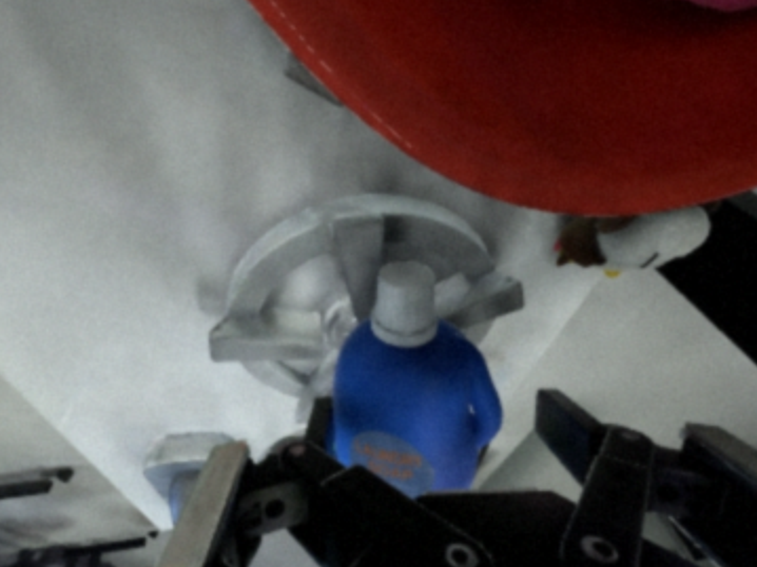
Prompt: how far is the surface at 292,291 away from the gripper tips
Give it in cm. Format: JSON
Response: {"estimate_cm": 7.9}

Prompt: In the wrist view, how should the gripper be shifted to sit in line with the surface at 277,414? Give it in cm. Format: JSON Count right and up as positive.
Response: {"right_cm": -8.7, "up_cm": -4.4}

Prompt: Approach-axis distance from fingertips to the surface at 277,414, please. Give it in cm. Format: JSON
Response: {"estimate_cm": 7.0}

